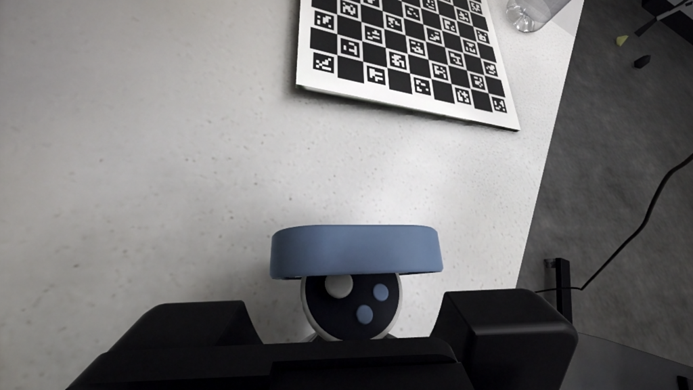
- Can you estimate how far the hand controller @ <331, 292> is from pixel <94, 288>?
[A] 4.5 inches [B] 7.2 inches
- B
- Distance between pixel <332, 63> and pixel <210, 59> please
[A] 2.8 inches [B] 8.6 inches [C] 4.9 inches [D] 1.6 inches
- C
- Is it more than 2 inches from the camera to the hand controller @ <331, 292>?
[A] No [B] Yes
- B
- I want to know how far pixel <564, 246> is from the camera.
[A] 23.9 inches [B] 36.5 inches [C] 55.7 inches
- C
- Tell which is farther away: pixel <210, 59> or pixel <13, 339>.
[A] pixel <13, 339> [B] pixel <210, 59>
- B
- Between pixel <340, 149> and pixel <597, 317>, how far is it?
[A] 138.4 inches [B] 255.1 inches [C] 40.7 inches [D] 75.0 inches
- D
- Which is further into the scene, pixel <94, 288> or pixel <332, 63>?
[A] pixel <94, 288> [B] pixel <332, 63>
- B
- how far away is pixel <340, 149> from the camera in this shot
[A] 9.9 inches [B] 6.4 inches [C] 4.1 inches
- A
